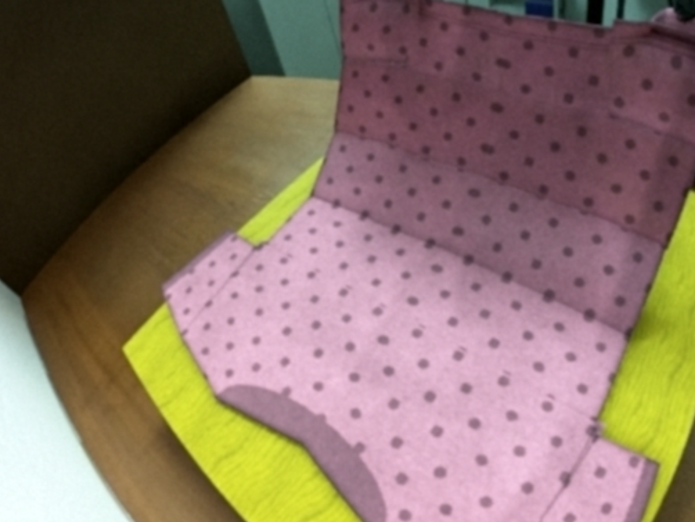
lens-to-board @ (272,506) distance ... 22.9 centimetres.
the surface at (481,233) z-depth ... 30.4 centimetres.
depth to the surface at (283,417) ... 26.5 centimetres.
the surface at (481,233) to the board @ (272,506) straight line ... 26.6 centimetres.
